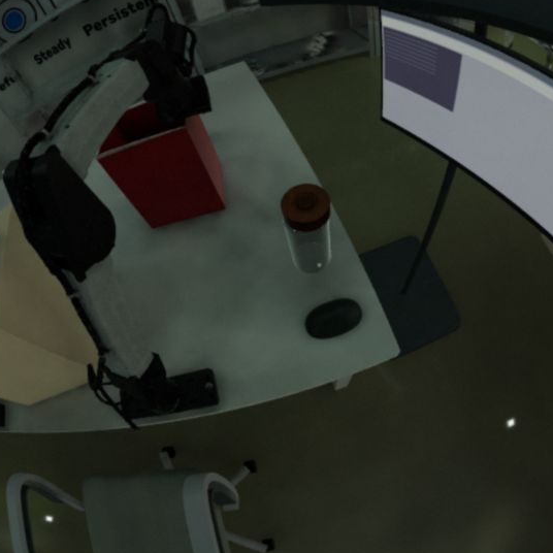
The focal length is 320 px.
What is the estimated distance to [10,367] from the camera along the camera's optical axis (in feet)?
1.407

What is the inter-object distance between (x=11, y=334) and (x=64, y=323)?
16.1 cm

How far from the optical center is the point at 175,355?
603mm

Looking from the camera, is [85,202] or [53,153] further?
[85,202]

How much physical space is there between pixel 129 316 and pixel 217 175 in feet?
1.472

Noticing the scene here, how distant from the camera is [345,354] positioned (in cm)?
55.3

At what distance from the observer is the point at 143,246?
0.741 m

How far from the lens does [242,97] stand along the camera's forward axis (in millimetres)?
959

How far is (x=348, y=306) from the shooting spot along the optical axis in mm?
561

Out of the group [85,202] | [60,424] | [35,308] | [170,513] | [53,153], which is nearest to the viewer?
[53,153]

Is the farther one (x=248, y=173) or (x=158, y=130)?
(x=248, y=173)

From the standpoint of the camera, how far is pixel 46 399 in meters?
0.588

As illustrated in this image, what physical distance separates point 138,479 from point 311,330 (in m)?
0.700

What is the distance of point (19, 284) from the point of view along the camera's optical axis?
0.428 meters

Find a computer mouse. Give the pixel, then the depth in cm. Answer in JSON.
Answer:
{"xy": [324, 324], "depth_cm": 55.4}

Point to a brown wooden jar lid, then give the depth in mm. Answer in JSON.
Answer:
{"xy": [307, 203], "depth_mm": 488}

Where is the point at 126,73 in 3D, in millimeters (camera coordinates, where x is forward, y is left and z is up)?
(292, 174, 238)

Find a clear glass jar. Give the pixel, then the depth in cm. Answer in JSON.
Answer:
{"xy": [317, 241], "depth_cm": 52.9}

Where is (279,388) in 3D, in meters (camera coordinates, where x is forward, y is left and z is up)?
(0.546, -0.008, -0.199)

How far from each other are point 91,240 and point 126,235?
53.6 centimetres
